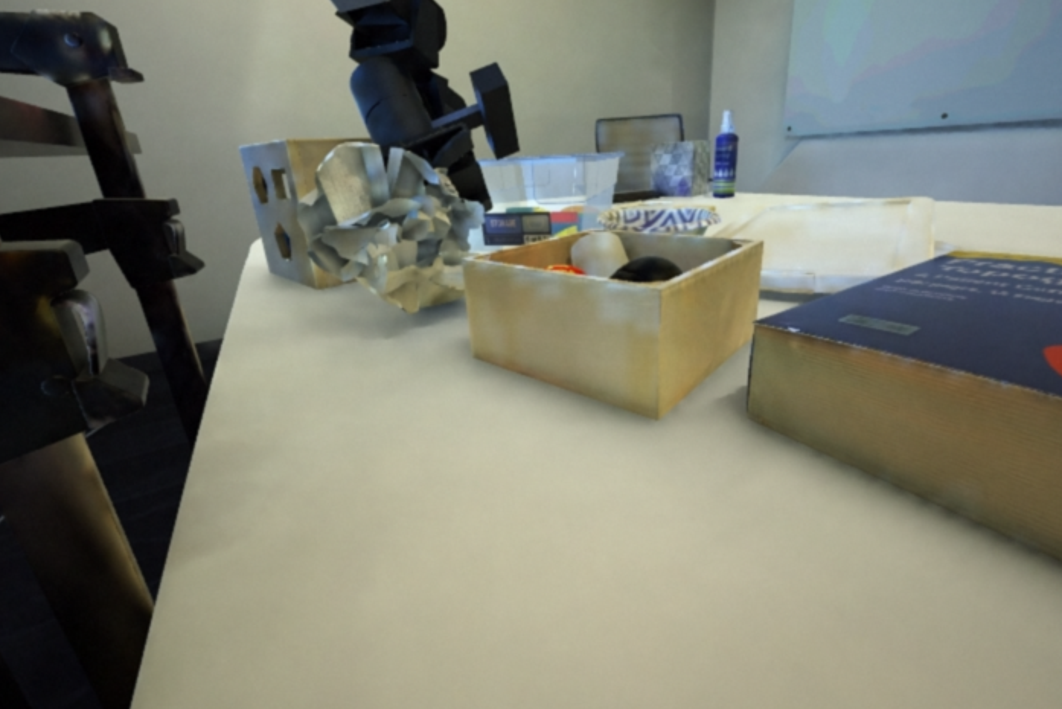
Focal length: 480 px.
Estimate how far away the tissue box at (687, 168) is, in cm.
122.0
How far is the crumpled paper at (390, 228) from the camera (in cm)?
34.8
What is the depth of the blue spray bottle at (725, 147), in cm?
104.1
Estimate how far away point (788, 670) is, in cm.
11.5
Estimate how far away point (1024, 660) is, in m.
0.115
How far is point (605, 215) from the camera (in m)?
0.617
